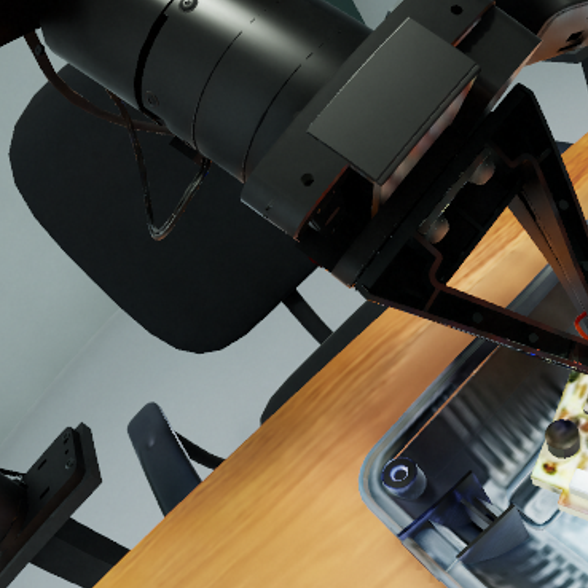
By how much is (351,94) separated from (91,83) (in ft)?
1.965

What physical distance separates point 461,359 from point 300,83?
12.0 cm

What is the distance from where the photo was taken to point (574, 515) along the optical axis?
0.148 metres

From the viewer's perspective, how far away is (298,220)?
0.300 feet

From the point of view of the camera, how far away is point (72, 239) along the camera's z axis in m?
0.624

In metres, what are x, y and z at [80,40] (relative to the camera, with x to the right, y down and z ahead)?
(-0.065, -0.076, 0.132)

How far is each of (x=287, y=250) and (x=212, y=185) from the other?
15.8cm

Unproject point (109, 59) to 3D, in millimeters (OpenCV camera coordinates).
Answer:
(-54, -67, 131)

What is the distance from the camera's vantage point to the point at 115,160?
61.8 cm

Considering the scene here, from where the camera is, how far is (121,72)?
0.432 feet

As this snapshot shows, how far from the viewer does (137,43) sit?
0.405ft

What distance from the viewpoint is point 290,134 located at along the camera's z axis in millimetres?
91

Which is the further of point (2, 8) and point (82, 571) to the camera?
point (82, 571)

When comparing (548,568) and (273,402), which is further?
(273,402)

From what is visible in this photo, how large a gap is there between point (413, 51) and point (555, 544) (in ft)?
0.538

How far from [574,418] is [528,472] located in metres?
0.029

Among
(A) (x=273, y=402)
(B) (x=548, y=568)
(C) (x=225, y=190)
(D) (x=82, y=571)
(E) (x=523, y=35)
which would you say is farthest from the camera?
(A) (x=273, y=402)

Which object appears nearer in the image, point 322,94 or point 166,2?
point 322,94

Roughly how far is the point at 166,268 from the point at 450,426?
0.571 m

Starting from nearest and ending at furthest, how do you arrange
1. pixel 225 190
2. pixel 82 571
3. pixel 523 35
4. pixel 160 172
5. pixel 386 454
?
pixel 523 35 < pixel 386 454 < pixel 82 571 < pixel 160 172 < pixel 225 190

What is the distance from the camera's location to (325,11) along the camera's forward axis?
0.392 feet

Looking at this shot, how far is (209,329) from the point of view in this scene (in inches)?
29.74

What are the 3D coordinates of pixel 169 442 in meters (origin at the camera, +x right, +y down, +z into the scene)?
(-0.129, 0.146, 0.498)
